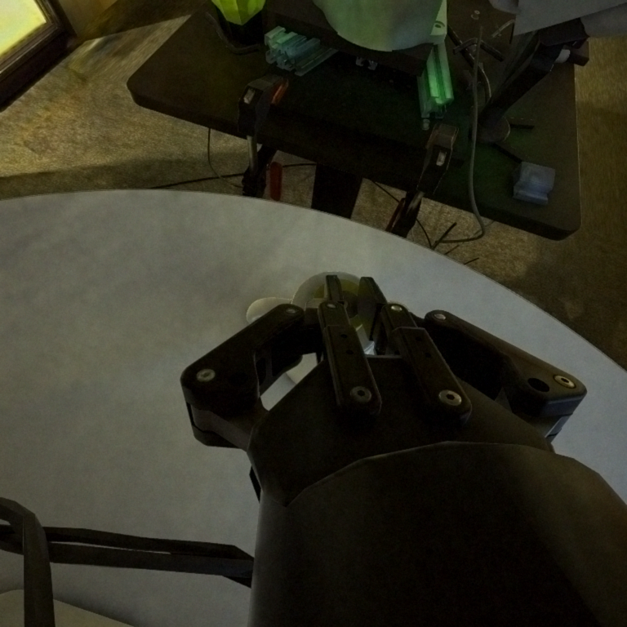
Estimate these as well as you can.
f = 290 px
Query: In the end effector's frame, what is the left/right and up/down move toward the black stand at (525, 57)? Use a full sentence.
Result: Before approaching the black stand at (525, 57), the arm must first move 227 mm right and 159 mm up.
Query: distance from fingertips to the grey stepped block at (539, 177)? Use a full sentence.
Result: The grey stepped block at (539, 177) is located 352 mm from the end effector's fingertips.
Query: How far left/right must the TCP travel to sit in line with the cord at (483, 230)? Use a full sentence.
Result: The left-right offset of the cord at (483, 230) with respect to the end effector is 198 mm right.
Query: Along the line the hand is pointing, how far ahead of the fingertips does the black stand at (525, 57) lie? Use a full sentence.
Result: Ignoring sideways offset, the black stand at (525, 57) is ahead of the fingertips along the gripper's pointing direction by 259 mm.
Query: So how far away from us is the cord at (483, 230) in this picture? Use a full sentence.
Result: The camera is separated from the cord at (483, 230) by 355 mm.
